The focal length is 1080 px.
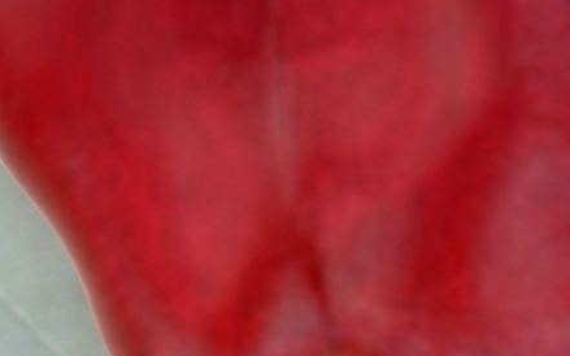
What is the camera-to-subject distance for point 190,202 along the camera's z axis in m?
0.092

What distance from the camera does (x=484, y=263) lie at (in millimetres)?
89

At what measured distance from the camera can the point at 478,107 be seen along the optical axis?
3.25 inches

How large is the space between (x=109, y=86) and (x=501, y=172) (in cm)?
3.3

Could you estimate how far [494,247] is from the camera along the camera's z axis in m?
0.088

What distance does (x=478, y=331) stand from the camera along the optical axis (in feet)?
0.305

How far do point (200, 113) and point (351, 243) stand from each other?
17 millimetres

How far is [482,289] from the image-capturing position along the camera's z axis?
0.090m

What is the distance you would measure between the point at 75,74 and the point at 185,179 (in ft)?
0.042

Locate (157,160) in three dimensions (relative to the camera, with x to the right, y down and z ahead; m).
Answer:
(-0.011, -0.001, 0.092)

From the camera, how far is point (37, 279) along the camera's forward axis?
164 millimetres

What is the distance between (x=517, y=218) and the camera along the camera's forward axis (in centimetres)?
8.7

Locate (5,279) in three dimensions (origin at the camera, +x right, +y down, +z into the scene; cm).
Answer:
(-4.3, 1.6, 16.3)

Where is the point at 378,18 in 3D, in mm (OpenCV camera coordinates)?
(7, -12, 83)

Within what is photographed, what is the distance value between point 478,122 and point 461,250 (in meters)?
0.011

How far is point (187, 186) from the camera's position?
9.2 centimetres

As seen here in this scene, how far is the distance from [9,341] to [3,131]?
0.260ft
